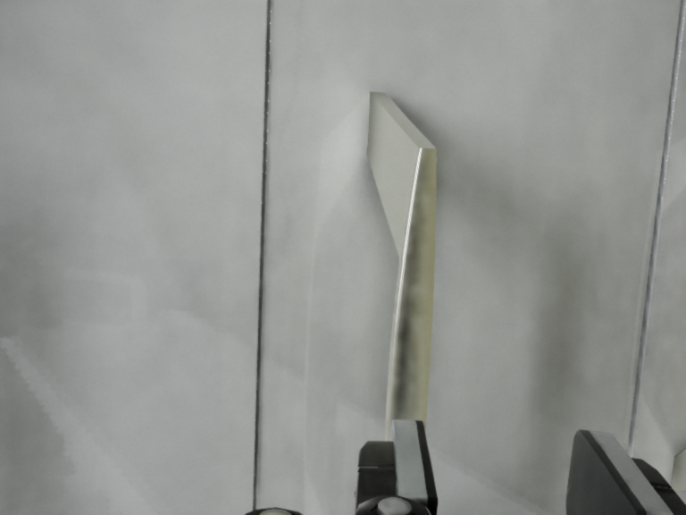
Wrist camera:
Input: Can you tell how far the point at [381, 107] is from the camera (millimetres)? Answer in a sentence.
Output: The camera is separated from the point at [381, 107] by 232 mm.
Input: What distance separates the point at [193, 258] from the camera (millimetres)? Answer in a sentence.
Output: Seen from the camera, the point at [193, 258] lies at a depth of 212 mm.
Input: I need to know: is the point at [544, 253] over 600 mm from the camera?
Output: Nope
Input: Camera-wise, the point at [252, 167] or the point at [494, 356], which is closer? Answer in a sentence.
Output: Between the point at [252, 167] and the point at [494, 356], the one that comes first in depth is the point at [252, 167].
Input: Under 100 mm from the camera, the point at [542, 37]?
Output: Nope
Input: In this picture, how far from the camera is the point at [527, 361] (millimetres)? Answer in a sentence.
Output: Judging by eye, the point at [527, 361] is 301 mm from the camera.
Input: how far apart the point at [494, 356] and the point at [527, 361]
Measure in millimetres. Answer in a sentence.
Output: The real-world distance between the point at [494, 356] and the point at [527, 361] is approximately 19 mm.
